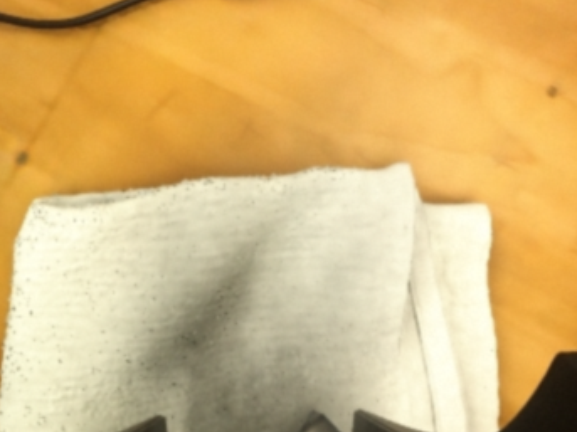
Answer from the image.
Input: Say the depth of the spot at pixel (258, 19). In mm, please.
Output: 207 mm
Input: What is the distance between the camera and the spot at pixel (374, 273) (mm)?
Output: 183 mm
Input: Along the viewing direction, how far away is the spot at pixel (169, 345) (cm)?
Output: 17.6 cm
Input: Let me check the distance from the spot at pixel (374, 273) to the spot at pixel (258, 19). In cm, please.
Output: 13.9 cm
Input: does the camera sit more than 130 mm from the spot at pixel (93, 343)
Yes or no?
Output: Yes
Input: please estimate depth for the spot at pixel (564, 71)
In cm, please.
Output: 21.7 cm
